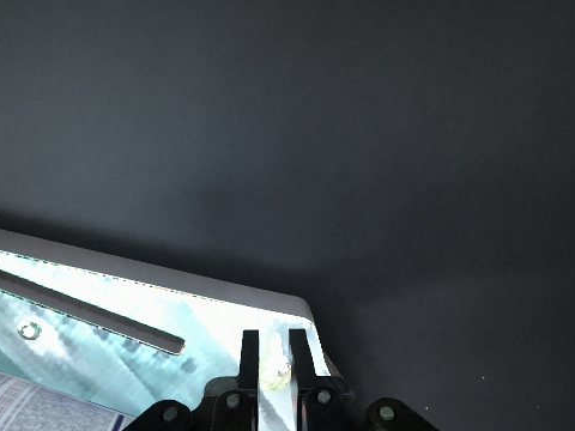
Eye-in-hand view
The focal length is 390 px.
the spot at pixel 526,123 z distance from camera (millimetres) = 176
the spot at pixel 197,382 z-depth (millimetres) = 180
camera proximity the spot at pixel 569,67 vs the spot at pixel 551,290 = spot at pixel 569,67
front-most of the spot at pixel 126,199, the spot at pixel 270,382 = spot at pixel 270,382
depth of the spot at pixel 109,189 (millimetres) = 172
